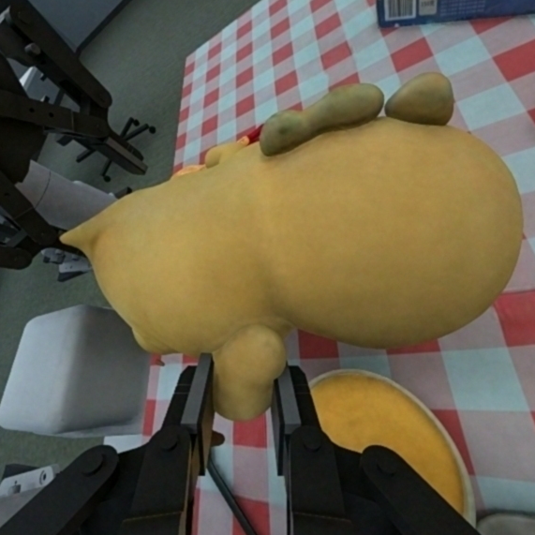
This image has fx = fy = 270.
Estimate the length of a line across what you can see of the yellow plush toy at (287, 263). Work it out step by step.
Physical span ≈ 17.2 cm
Opposite edges: (139, 345), (494, 151)
Span in pixels = √((494 − 139)² + (345 − 151)²) = 405 px
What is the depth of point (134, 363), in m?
0.547
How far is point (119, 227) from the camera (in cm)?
13.1
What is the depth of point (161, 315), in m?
0.110
